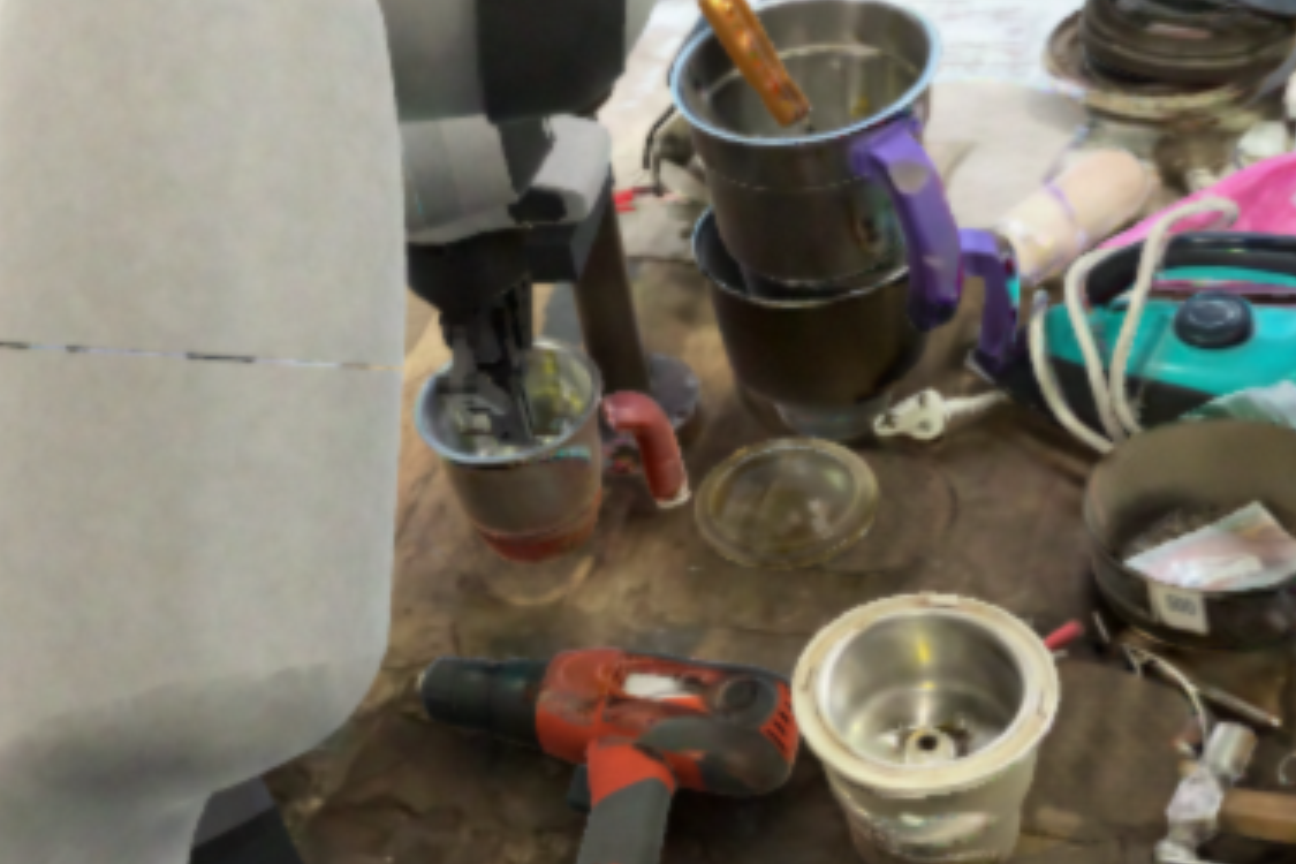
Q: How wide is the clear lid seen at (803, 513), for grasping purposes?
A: Around 10.9 centimeters across.
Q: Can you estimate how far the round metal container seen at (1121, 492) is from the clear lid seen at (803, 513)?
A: roughly 17.9 centimeters
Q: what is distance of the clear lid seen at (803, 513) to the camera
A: I'd say 115.9 centimeters.
